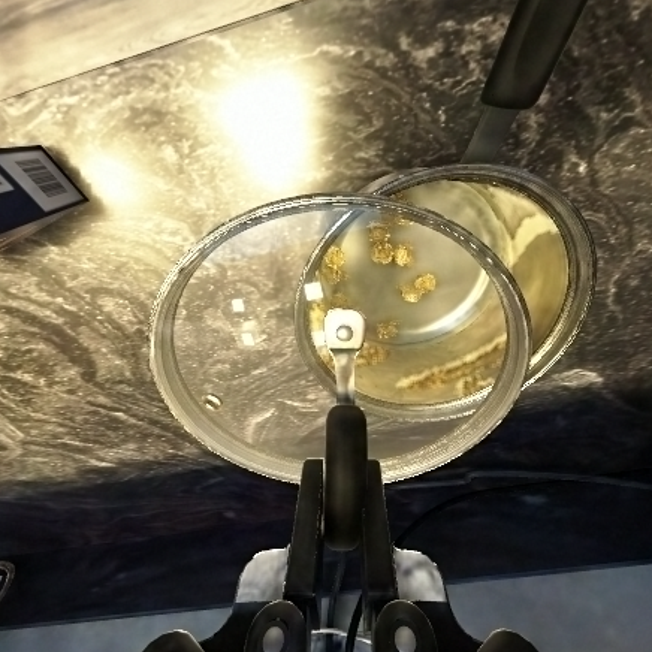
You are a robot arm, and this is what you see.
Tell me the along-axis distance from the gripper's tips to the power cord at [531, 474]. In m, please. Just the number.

0.206

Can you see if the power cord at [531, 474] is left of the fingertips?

nope

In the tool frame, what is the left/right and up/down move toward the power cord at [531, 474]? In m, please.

right by 0.265, then down by 0.284

